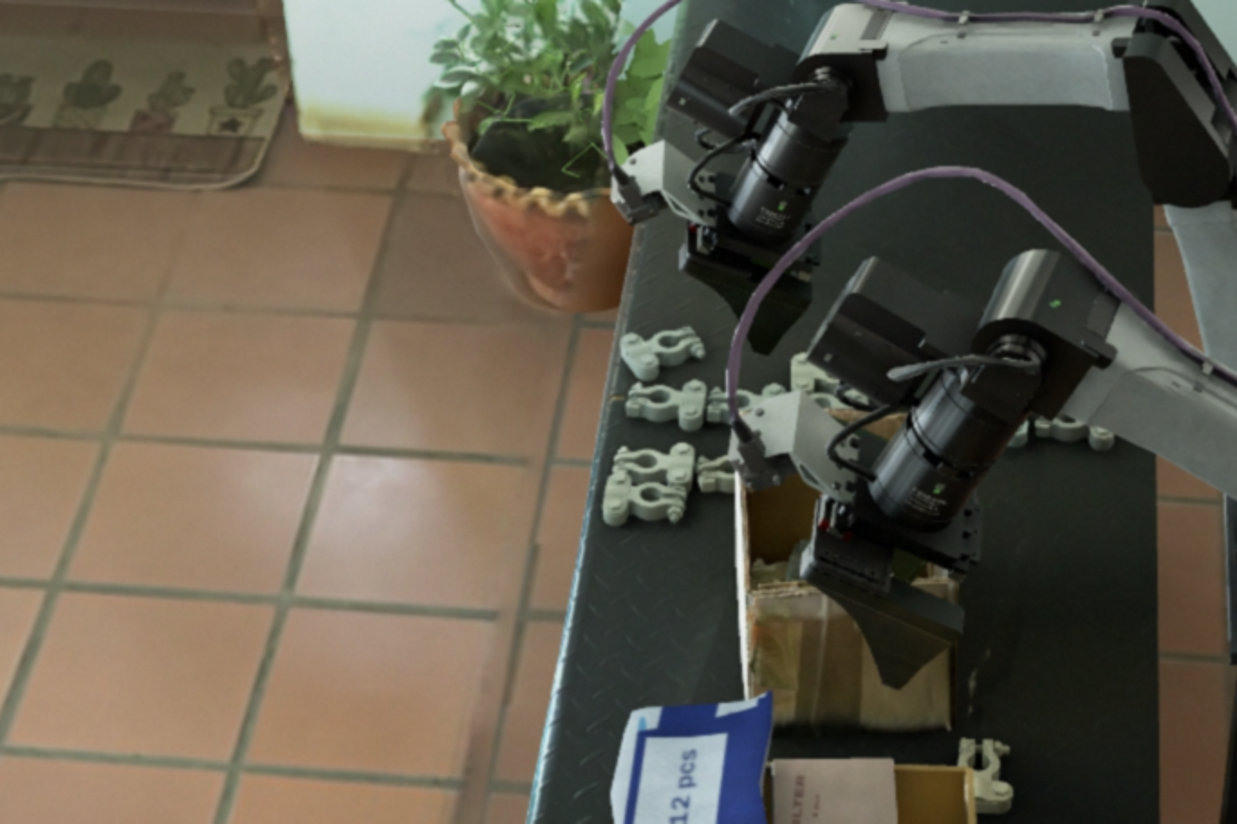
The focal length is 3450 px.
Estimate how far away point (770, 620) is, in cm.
236.8
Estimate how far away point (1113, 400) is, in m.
1.914
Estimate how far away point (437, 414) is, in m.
4.286
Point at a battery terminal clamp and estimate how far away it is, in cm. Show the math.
Location: (625, 503)
Edges: (603, 498), (686, 498)
Size in pixels = 686 - 603 = 83 px
Real size: about 6.3 cm
Depth = focal length * real size / size in pixels = 3450 * 6.3 / 83 = 261.9 cm
